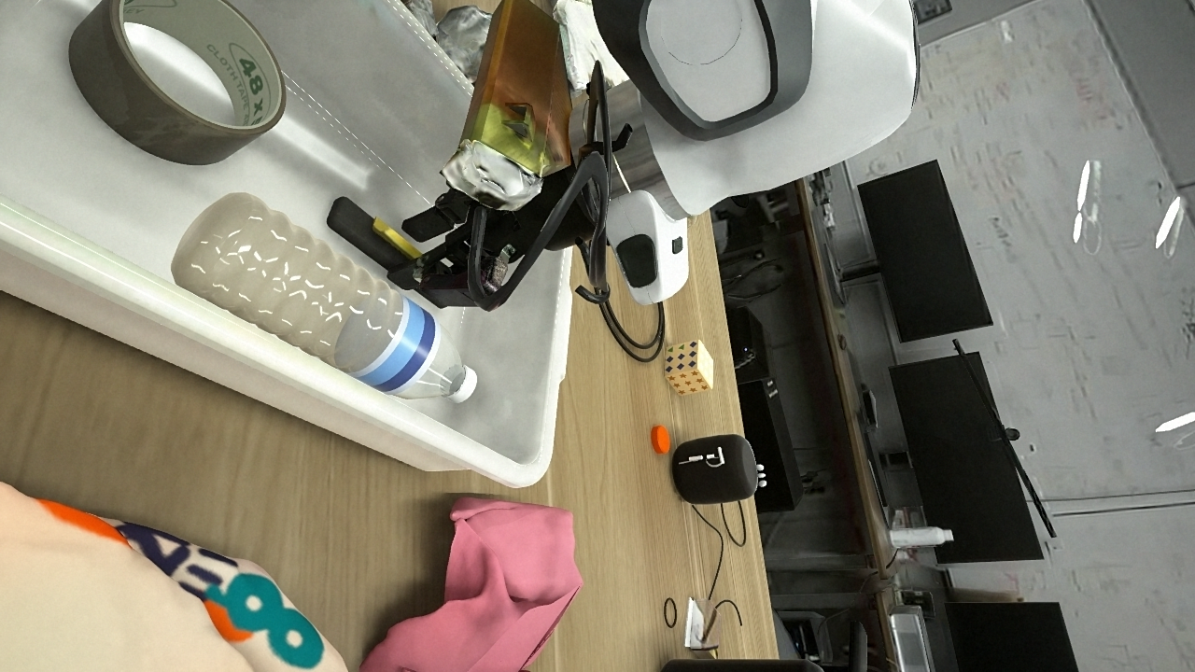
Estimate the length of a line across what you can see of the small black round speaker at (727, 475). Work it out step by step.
True size ≈ 10.3 cm
Opposite edges: (703, 504), (751, 448)
Apparent size = √((751 − 703)² + (504 − 448)²) = 74 px
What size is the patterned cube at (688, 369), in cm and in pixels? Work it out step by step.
True size ≈ 7.8 cm
Opposite edges: (683, 342), (693, 392)
Apparent size = √((693 − 683)² + (392 − 342)²) = 51 px
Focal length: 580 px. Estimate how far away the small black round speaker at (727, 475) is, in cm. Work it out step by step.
Distance from the camera = focal length × true size / apparent size = 580 × 10.3 / 74 = 80.7 cm
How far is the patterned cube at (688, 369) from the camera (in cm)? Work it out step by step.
Distance from the camera = focal length × true size / apparent size = 580 × 7.8 / 51 = 88.7 cm
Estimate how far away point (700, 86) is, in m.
0.259
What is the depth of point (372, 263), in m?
0.433
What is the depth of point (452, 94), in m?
0.424
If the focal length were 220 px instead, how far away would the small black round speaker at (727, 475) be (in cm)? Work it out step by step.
Distance from the camera = focal length × true size / apparent size = 220 × 10.3 / 74 = 30.6 cm
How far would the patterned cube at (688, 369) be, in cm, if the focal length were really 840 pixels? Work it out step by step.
Distance from the camera = focal length × true size / apparent size = 840 × 7.8 / 51 = 128.5 cm
